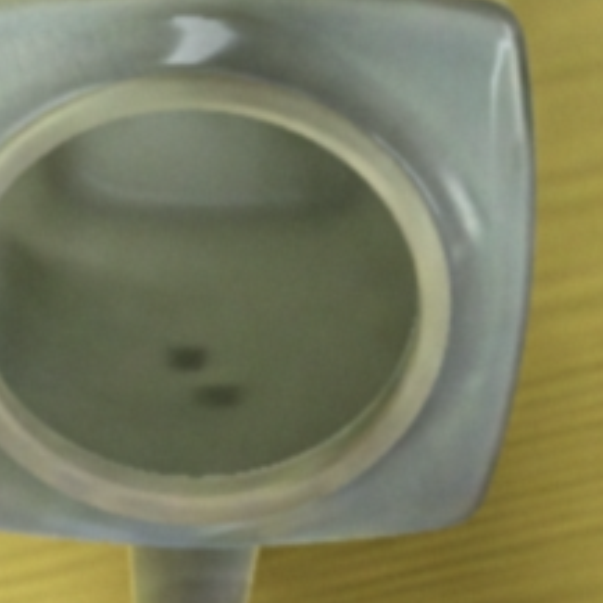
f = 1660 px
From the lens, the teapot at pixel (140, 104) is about 143 millimeters away.
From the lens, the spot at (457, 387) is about 161 millimeters away.
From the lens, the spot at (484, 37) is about 146 millimeters away.
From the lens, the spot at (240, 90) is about 143 millimeters away.
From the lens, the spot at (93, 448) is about 183 millimeters away.
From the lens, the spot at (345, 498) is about 167 millimeters away.
